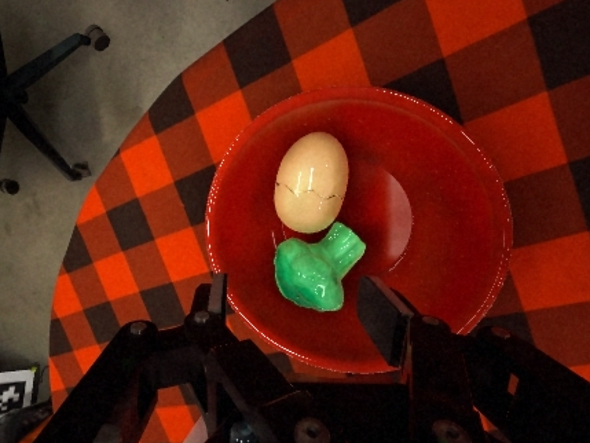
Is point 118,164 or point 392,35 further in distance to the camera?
point 118,164

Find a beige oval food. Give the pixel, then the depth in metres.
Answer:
(310, 171), 0.207 metres

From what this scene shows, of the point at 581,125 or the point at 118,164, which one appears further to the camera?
the point at 118,164

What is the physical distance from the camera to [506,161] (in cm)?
22.8

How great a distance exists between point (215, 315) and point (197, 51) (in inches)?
41.70

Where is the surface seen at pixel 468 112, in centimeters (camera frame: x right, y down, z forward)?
(9.7, -6.4, 22.7)

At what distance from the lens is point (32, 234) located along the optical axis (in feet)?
4.251

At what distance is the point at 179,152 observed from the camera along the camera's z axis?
0.272 meters

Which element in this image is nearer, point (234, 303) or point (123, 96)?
point (234, 303)

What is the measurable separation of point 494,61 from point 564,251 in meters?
0.116

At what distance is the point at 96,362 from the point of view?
8.5 centimetres

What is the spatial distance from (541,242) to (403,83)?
4.90 inches

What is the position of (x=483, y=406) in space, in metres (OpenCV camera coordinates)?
(0.057, 0.058, 0.120)

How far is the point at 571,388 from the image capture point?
100 millimetres

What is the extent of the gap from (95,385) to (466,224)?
0.197 m

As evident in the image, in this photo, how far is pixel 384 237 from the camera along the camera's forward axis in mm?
250

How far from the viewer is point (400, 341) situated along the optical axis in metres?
0.134

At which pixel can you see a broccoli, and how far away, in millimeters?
[317, 284], 216 millimeters

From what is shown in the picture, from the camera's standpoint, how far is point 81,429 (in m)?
0.065
